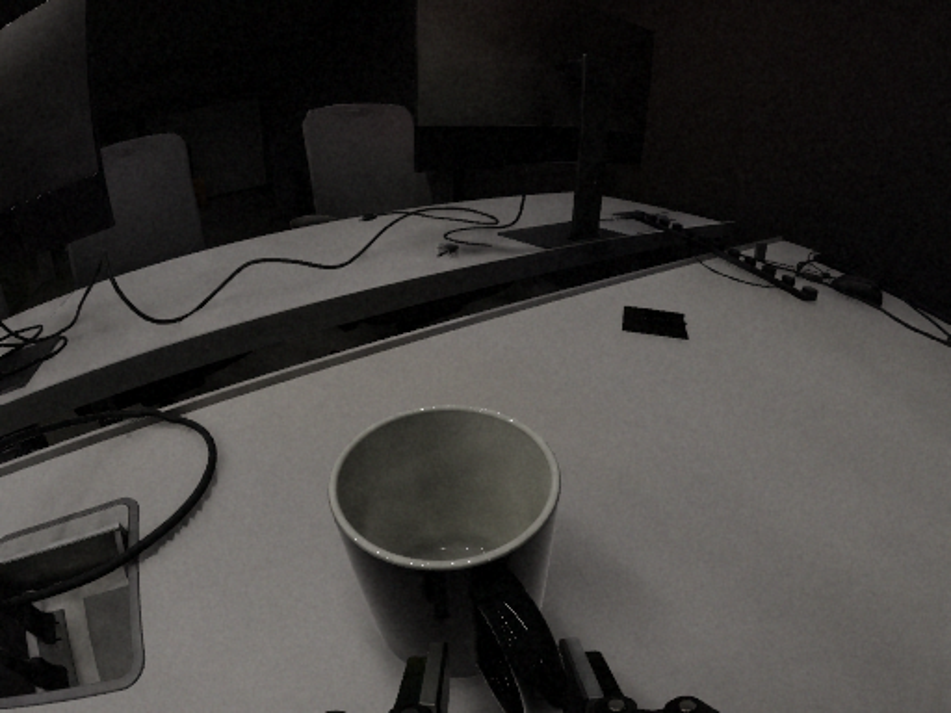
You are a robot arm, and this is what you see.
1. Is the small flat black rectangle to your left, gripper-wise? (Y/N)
N
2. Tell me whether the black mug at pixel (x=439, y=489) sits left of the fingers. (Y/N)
Y
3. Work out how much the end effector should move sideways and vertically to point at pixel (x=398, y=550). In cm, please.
left 4.9, up 1.4
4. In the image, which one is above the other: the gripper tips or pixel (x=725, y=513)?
pixel (x=725, y=513)
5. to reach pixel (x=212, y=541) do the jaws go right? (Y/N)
N
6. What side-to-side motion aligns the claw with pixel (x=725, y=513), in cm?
right 14.9
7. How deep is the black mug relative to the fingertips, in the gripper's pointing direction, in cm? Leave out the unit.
6.9
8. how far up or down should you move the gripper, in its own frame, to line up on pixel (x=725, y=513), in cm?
up 1.5
